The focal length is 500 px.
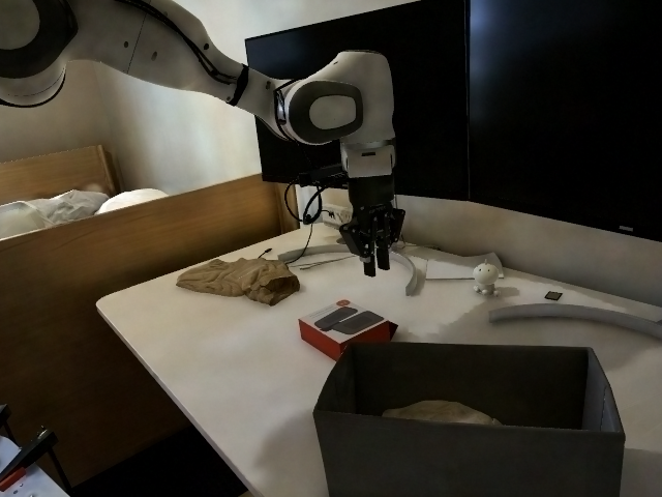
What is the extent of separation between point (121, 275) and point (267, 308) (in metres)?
0.516

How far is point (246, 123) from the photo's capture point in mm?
1843

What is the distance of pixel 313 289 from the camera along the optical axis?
3.712 feet

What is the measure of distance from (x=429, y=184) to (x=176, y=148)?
177.3 centimetres

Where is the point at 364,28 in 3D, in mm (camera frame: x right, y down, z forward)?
(67, -440, 1007)

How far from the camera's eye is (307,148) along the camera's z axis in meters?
1.215

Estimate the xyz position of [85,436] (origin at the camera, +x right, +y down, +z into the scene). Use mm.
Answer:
(-683, 522, 1364)

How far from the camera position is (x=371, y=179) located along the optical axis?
786 millimetres

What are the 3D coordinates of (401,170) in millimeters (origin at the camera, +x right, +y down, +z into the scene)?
(146, -162, 1047)

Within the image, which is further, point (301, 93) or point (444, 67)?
point (444, 67)

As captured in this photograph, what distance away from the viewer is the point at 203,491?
164.9 cm

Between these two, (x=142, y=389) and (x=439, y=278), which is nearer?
(x=439, y=278)

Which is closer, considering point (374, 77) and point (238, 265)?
point (374, 77)

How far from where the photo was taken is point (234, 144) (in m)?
1.967

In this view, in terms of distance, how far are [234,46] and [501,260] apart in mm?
1195

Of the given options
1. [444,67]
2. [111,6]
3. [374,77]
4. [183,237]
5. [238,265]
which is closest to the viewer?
[111,6]

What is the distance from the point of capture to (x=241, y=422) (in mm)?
721

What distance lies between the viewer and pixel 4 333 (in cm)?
119.0

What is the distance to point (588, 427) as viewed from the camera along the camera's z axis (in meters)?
0.576

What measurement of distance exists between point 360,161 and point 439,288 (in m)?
0.428

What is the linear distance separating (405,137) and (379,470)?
67.5cm

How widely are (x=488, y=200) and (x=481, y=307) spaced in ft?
0.666

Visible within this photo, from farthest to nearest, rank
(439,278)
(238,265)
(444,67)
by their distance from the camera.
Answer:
(238,265)
(439,278)
(444,67)
